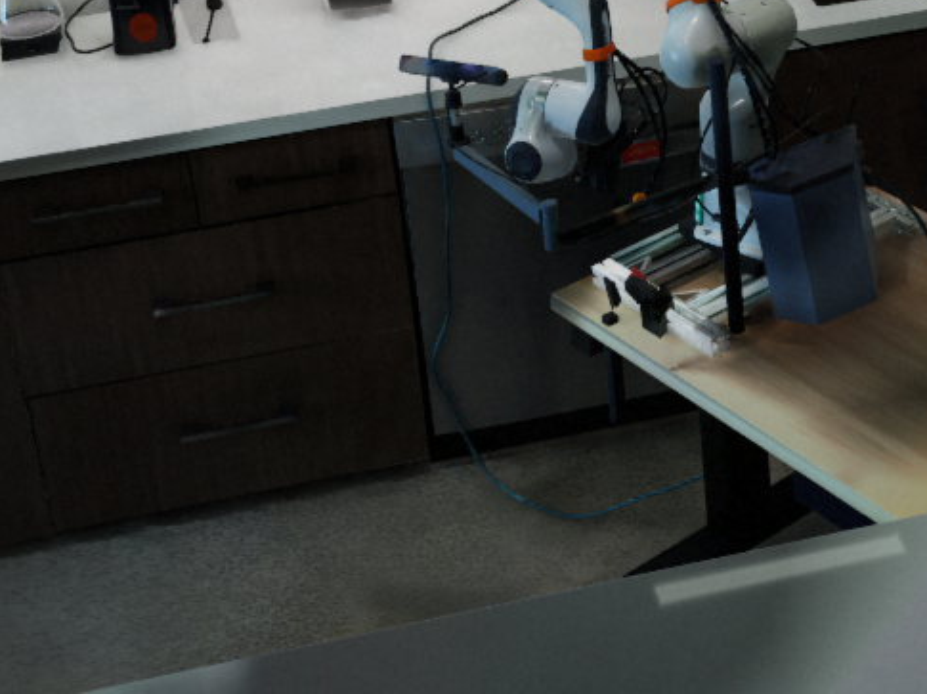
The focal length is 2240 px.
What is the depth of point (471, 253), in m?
4.267
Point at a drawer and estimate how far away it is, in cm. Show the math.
Location: (203, 408)
Endpoints: (40, 465), (420, 389)
Apparent size = sqrt((420 - 40)^2 + (465 - 389)^2) = 388 px
Physical size ≈ 72.7 cm
Depth = focal length * physical size / apparent size = 2240 * 72.7 / 388 = 419.7 cm
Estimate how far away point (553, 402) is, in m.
4.473
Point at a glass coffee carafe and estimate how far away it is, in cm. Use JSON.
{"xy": [44, 10], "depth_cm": 433.3}
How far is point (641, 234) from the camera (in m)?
4.347
